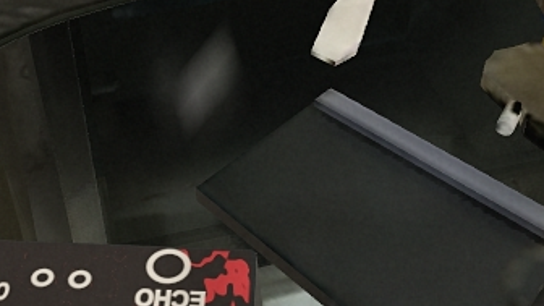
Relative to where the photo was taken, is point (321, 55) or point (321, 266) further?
point (321, 55)

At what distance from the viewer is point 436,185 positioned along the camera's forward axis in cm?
40.7

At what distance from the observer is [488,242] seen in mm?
383

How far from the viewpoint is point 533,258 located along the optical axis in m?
0.38

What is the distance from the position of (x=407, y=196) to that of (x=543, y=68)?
119mm

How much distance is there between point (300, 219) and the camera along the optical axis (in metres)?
0.39

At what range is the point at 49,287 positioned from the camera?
12.38 inches

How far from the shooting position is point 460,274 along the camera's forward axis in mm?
370

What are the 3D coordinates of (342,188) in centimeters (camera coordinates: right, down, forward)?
(3.1, 1.6, 40.4)

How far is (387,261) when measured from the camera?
14.73 inches

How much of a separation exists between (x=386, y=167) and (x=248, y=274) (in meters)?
0.12

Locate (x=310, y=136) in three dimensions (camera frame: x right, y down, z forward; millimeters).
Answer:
(18, -8, 429)

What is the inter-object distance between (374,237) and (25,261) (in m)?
0.15

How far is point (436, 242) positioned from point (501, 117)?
92 mm

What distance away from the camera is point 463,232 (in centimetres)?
38.7
